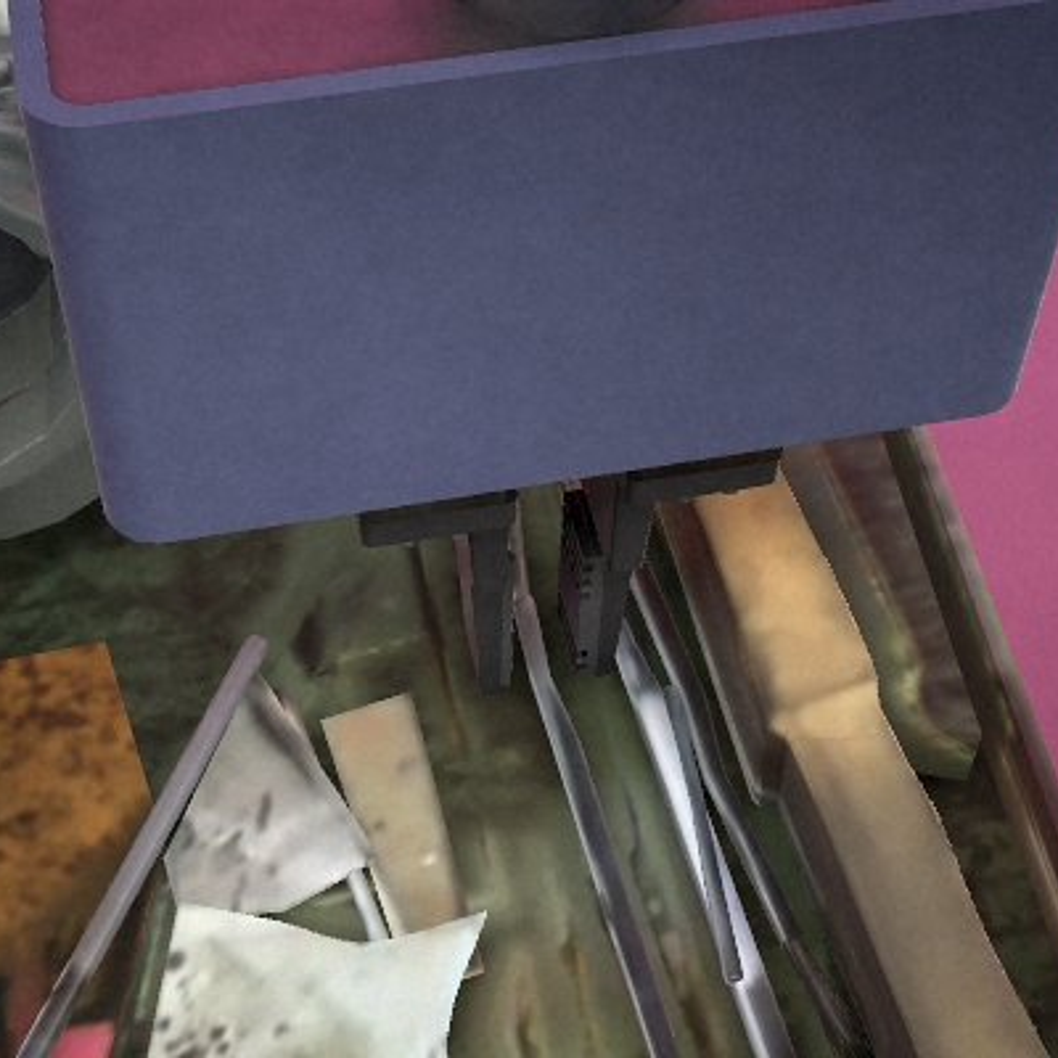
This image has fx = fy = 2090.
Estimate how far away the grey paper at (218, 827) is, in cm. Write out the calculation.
True span ≈ 3.3 cm
Edges: (164, 863), (317, 764)
Apparent span = √((317 - 164)² + (863 - 764)²) = 182 px
Distance from the camera = focal length · true span / apparent span = 2090 · 3.3 / 182 = 37.9 cm
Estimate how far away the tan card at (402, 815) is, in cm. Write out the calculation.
True span ≈ 1.5 cm
Edges: (362, 828), (440, 804)
Apparent span = √((440 - 362)² + (828 - 804)²) = 82 px
Distance from the camera = focal length · true span / apparent span = 2090 · 1.5 / 82 = 38.2 cm
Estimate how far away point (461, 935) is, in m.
0.36
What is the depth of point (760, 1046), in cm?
35.1
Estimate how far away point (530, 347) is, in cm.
30.5
